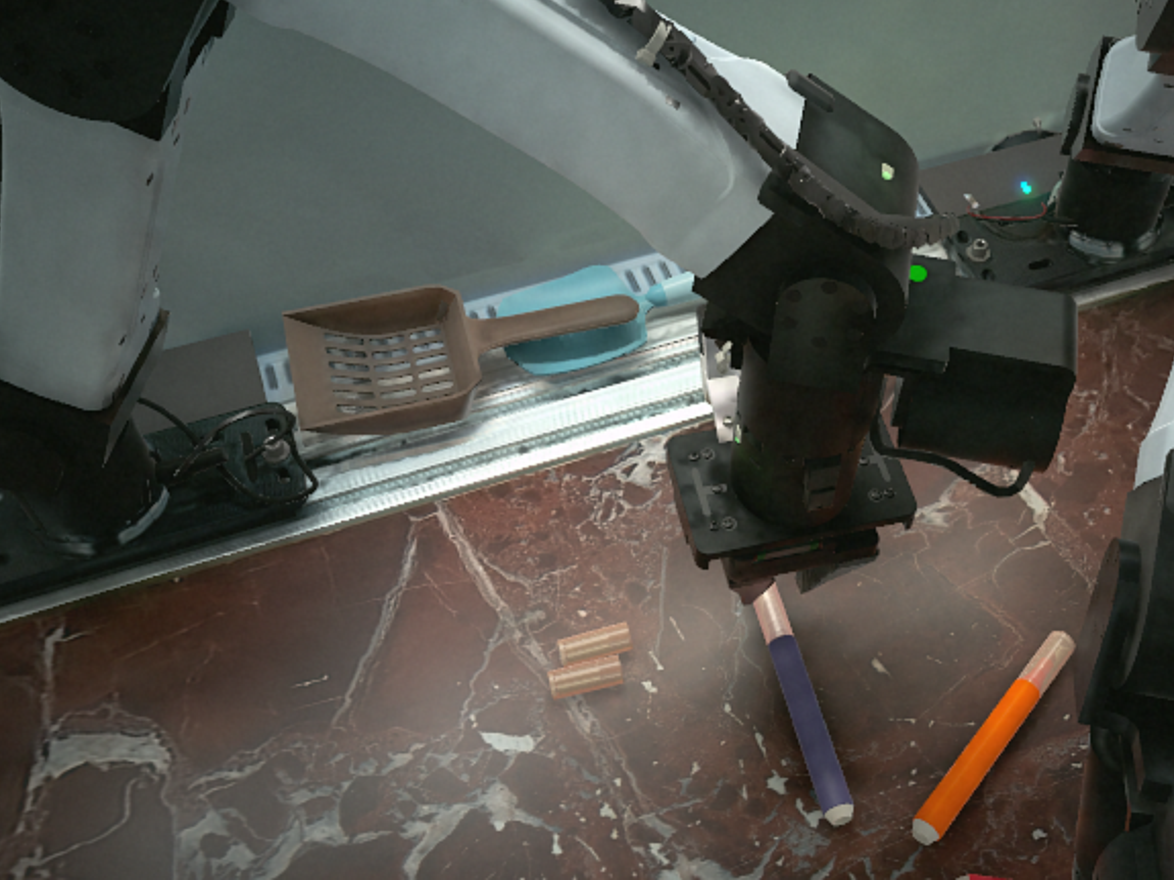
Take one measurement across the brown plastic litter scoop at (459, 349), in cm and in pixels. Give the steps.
Physical size: about 19.5 cm
Edge pixels: (292, 381), (636, 317)
Size in the image = sqrt((636 - 292)^2 + (381 - 317)^2) = 350 px
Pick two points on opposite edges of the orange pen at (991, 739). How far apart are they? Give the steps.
Physical size: about 9.8 cm
Edge pixels: (917, 840), (1033, 684)
Size in the image = sqrt((1033 - 917)^2 + (840 - 684)^2) = 194 px
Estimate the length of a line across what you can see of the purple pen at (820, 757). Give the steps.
Physical size: about 9.8 cm
Edge pixels: (780, 635), (843, 823)
Size in the image = sqrt((843 - 780)^2 + (823 - 635)^2) = 198 px
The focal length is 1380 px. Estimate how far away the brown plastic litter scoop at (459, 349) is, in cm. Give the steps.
Distance from the camera = focal length * physical size / size in the image = 1380 * 19.5 / 350 = 76.9 cm
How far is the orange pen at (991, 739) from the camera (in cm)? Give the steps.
Distance from the camera = focal length * physical size / size in the image = 1380 * 9.8 / 194 = 69.7 cm
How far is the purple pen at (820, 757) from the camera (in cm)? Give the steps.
Distance from the camera = focal length * physical size / size in the image = 1380 * 9.8 / 198 = 68.3 cm
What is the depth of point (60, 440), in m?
0.615
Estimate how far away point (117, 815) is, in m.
0.646
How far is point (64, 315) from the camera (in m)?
0.558
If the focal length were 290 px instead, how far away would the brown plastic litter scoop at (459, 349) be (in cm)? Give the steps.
Distance from the camera = focal length * physical size / size in the image = 290 * 19.5 / 350 = 16.2 cm
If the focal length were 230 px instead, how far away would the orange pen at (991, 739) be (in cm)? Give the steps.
Distance from the camera = focal length * physical size / size in the image = 230 * 9.8 / 194 = 11.6 cm
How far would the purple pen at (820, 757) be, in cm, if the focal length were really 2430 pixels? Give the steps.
Distance from the camera = focal length * physical size / size in the image = 2430 * 9.8 / 198 = 120.3 cm
